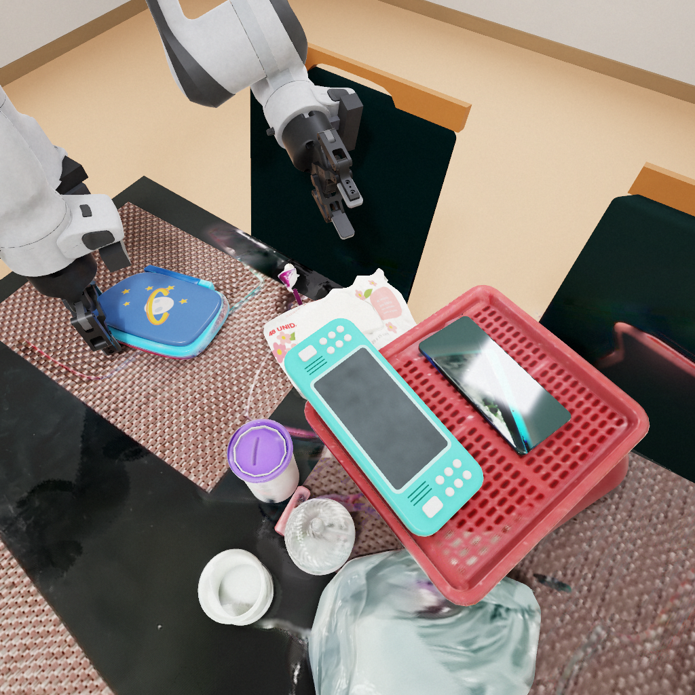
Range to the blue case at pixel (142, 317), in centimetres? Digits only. 66.9
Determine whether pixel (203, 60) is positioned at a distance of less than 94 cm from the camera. yes
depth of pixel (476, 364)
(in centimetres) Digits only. 53.2
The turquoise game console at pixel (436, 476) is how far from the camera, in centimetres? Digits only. 44.2
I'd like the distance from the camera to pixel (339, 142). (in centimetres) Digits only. 64.1
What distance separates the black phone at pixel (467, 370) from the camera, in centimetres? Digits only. 52.7
